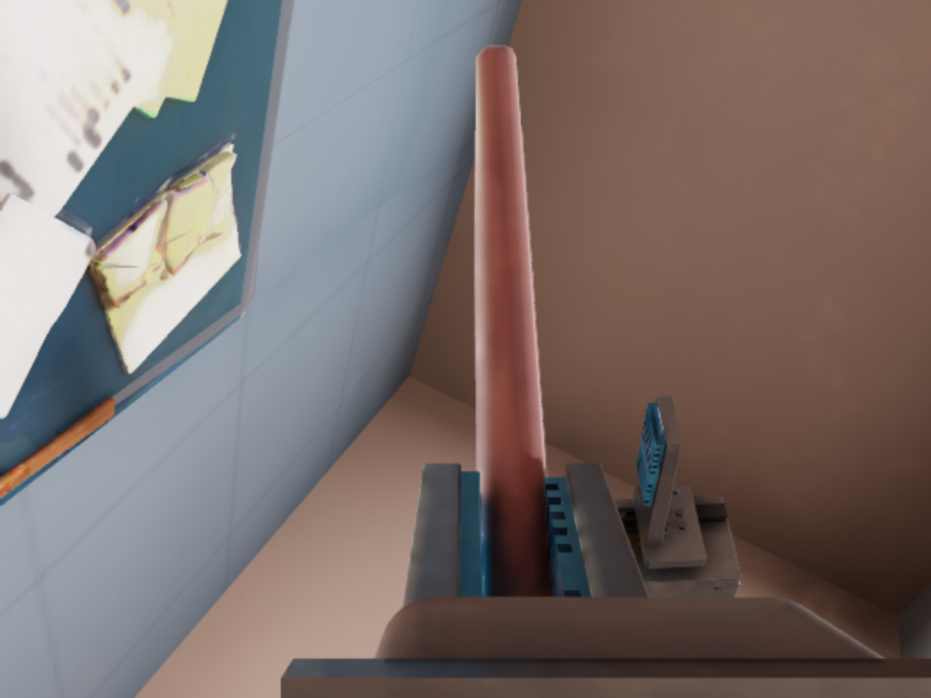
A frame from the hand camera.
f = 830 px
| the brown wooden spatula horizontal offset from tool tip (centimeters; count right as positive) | -21.9 |
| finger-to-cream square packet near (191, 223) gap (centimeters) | 35.9 |
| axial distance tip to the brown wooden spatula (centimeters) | 27.8 |
